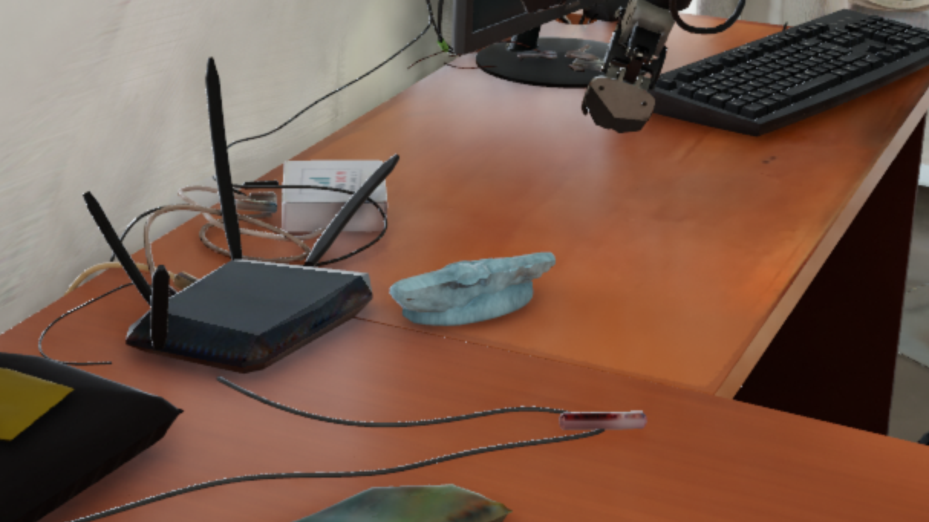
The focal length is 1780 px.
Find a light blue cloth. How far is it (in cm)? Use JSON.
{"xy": [498, 279], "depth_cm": 138.6}
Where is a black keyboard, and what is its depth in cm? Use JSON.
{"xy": [773, 84], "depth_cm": 190.9}
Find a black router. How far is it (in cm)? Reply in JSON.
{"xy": [216, 319], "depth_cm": 132.0}
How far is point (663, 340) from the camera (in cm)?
135.2
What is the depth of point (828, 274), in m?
2.27
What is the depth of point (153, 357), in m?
1.32
